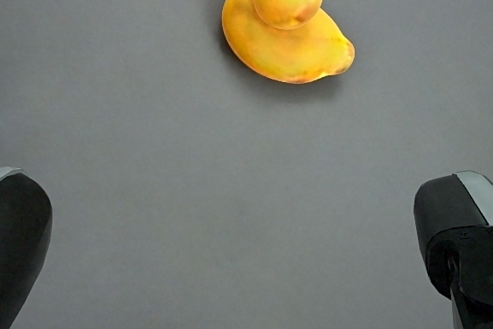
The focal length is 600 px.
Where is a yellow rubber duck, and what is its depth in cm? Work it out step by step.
Position in the image: (289, 39)
Opposite edges: (230, 46), (322, 2)
Apparent size = √((322 - 230)² + (46 - 2)²) = 102 px
Actual size ≈ 6.1 cm
Distance = focal length · actual size / apparent size = 600 · 6.1 / 102 = 35.9 cm
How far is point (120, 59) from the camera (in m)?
0.337
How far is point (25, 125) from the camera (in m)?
0.305
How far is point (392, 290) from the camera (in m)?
0.357
